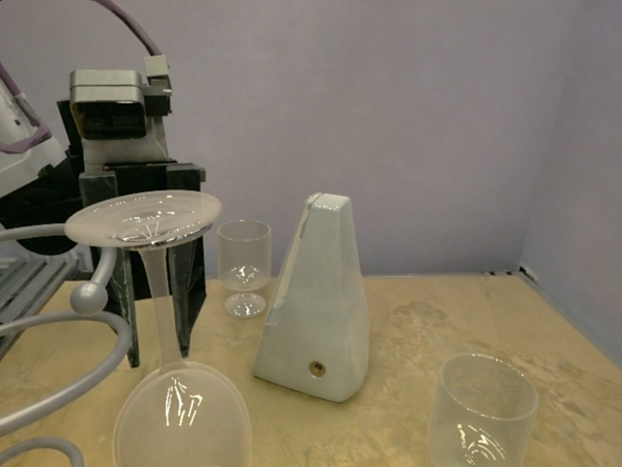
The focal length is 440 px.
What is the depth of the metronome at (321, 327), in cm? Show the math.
Real size ≈ 18.6 cm
Edges: (302, 393), (353, 219)
Size in pixels = √((353 - 302)² + (393 - 219)²) = 181 px
Distance from the camera = focal length × real size / size in pixels = 440 × 18.6 / 181 = 45.2 cm
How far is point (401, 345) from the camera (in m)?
0.542
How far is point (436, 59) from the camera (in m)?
0.650
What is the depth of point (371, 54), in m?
0.639
